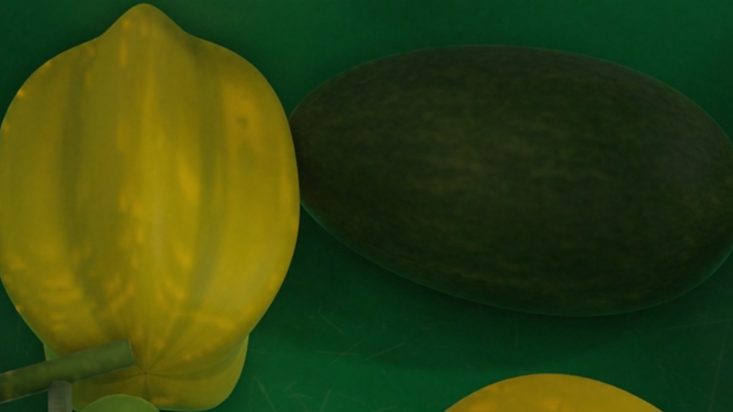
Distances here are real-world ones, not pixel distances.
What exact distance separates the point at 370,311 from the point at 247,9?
76 millimetres

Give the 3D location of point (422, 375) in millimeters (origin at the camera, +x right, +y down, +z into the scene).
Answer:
(12, 35, 475)

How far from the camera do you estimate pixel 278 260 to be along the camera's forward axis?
17.50 inches

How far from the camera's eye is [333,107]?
477 mm

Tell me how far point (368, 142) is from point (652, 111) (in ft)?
0.19

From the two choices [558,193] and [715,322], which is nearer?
[558,193]

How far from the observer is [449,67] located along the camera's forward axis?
0.47 metres

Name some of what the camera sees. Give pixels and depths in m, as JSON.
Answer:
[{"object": "green grapes", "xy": [110, 353], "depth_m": 0.425}, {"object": "avocado", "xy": [498, 142], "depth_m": 0.457}]

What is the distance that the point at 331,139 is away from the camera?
1.556ft

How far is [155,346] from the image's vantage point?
43.1 cm

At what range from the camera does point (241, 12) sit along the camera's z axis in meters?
0.51

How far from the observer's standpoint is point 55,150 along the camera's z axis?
1.513 ft

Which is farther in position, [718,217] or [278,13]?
[278,13]

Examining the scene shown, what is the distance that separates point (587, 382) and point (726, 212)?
0.10 metres

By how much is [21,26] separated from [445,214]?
4.58 inches

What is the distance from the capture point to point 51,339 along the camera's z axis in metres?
0.43

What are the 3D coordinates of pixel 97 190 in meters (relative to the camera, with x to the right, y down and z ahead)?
(-0.052, -0.003, 0.441)
